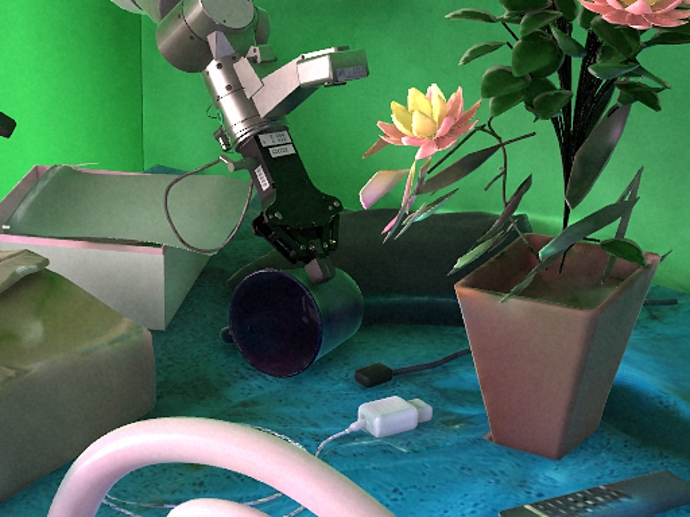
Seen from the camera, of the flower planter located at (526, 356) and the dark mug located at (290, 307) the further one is the dark mug.
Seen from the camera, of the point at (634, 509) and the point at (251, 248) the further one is the point at (251, 248).
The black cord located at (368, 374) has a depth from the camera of 1.77 m.
